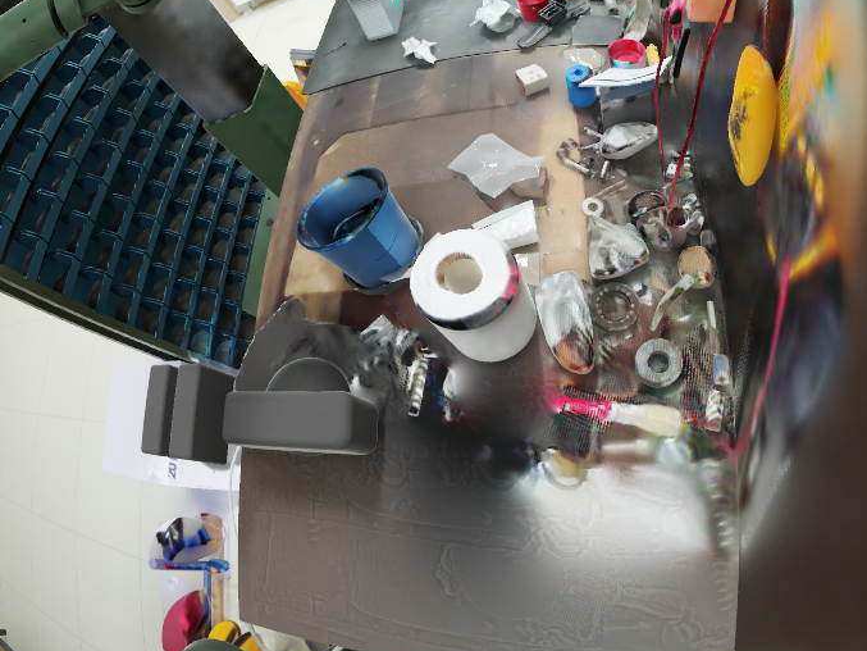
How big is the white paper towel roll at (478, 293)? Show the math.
Actual size ≈ 14.8 cm
Opposite edges: (424, 245), (530, 338)
Apparent size = √((530 - 424)² + (338 - 245)²) = 141 px
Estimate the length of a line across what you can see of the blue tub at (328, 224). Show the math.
Actual size ≈ 10.0 cm
Opposite edges: (337, 267), (394, 197)
Apparent size = √((394 - 337)² + (267 - 197)²) = 90 px
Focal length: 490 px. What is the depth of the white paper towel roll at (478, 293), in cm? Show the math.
Depth = focal length · actual size / apparent size = 490 · 14.8 / 141 = 51.4 cm
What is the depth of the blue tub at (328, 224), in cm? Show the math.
Depth = focal length · actual size / apparent size = 490 · 10.0 / 90 = 54.4 cm
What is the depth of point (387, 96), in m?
0.709
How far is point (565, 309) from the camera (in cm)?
49.0
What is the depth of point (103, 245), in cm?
102.0
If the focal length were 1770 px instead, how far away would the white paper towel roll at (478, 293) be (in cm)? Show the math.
Depth = focal length · actual size / apparent size = 1770 · 14.8 / 141 = 185.8 cm
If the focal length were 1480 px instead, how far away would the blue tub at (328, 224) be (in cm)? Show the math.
Depth = focal length · actual size / apparent size = 1480 · 10.0 / 90 = 164.4 cm
